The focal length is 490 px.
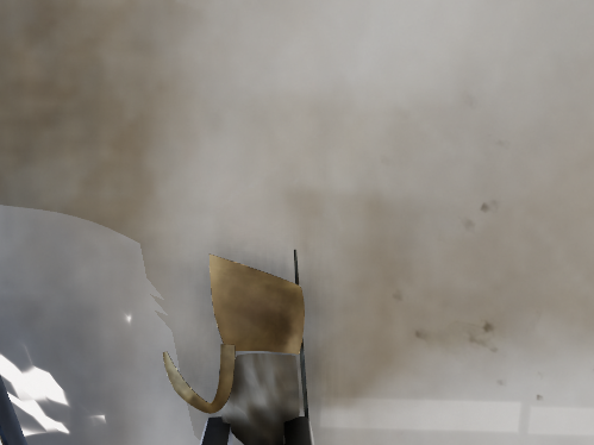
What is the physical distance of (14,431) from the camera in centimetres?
10.1

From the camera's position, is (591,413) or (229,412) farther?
(591,413)

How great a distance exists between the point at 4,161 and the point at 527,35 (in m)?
0.137

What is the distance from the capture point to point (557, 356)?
0.457ft

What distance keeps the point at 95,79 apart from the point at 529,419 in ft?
0.494

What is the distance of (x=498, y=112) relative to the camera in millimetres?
128

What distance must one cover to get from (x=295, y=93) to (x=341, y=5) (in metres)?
0.024

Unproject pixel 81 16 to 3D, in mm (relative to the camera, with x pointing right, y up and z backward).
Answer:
(-53, 51, -120)

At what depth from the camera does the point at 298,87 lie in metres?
0.125

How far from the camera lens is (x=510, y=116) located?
0.129 m

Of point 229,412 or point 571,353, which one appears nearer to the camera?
point 229,412

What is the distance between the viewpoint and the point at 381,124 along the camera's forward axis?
0.127 metres

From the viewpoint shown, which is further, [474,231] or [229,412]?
[474,231]

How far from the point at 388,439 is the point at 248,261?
0.217 ft

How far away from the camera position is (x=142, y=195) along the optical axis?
12.7 centimetres

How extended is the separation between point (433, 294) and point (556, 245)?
35 millimetres

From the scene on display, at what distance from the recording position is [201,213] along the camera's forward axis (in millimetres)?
129

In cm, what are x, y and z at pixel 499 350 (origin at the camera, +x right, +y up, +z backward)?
(5.6, -3.6, -13.8)

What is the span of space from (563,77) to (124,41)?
0.111 metres

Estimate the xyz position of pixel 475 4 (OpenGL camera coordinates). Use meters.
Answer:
(0.044, 0.054, -0.124)

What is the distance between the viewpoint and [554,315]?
138 millimetres
